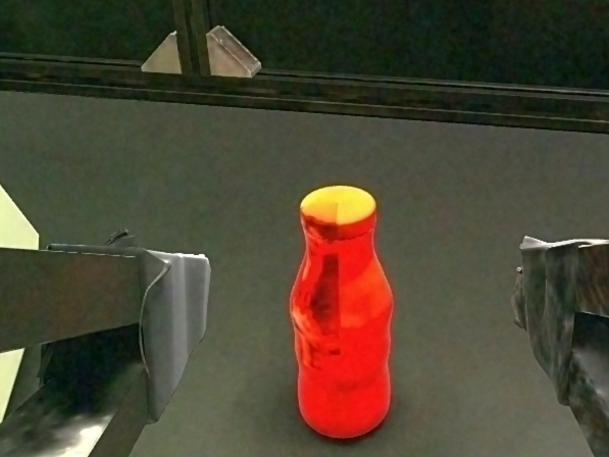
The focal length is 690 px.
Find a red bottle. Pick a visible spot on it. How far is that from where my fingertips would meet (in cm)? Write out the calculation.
Where the fingertips would meet: pixel (361, 272), depth ≈ 12.7 cm
Red bottle: pixel (337, 393), depth ≈ 20.3 cm
Forward = object depth - fingertip depth = 20.3 - 12.7 = 7.6 cm
Right of the fingertips ≈ -0.9 cm
Down from the fingertips ≈ 4.7 cm
Straight-line distance = sqrt(forward^2 + right^2 + down^2) = sqrt(7.6^2 + (-0.9)^2 + 4.7^2) = 9.0 cm
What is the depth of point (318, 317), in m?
0.191
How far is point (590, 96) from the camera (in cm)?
41.0
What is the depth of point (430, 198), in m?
0.342
